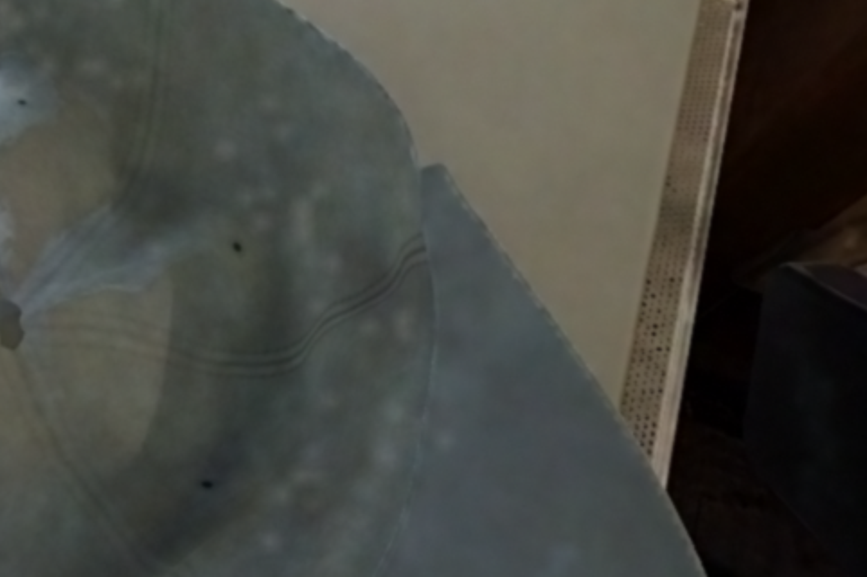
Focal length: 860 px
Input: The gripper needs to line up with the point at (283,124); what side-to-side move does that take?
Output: left by 1 centimetre
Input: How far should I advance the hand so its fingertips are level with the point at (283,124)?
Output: 15 centimetres
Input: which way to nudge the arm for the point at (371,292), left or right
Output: right
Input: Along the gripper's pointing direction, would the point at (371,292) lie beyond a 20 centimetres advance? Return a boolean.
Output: false
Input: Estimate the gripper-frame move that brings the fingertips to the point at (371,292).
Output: right by 1 centimetre / down by 4 centimetres / forward by 11 centimetres
